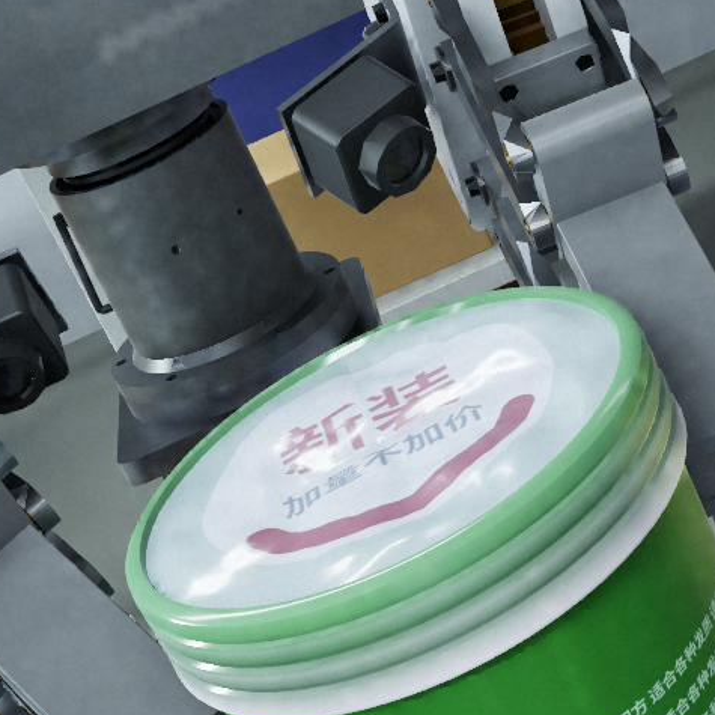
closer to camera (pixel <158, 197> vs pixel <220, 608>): pixel <220, 608>
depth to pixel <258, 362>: 1035 millimeters
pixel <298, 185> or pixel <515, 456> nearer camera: pixel <515, 456>
